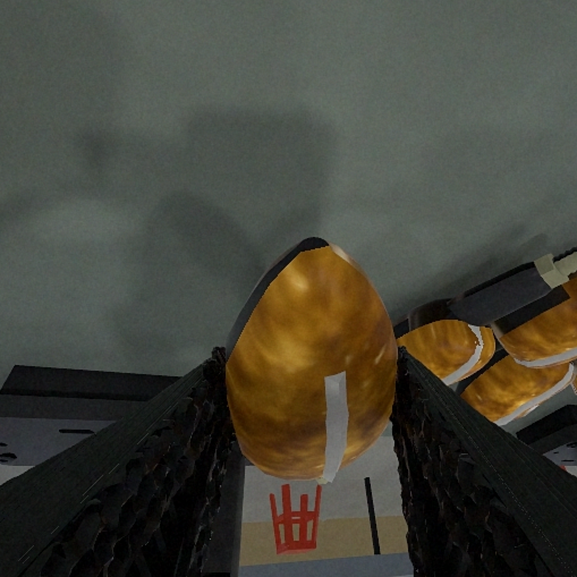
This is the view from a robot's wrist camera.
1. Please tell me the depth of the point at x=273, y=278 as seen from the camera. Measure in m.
Approximately 0.065 m.
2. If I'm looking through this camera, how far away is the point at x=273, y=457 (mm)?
Close to 89 mm.
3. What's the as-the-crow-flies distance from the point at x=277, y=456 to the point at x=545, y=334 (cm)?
~11.3 cm
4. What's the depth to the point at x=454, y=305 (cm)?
The point at x=454, y=305 sits about 14.1 cm away.
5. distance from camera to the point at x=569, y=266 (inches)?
Maybe 4.4 in.
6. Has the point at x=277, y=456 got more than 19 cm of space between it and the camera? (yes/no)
no
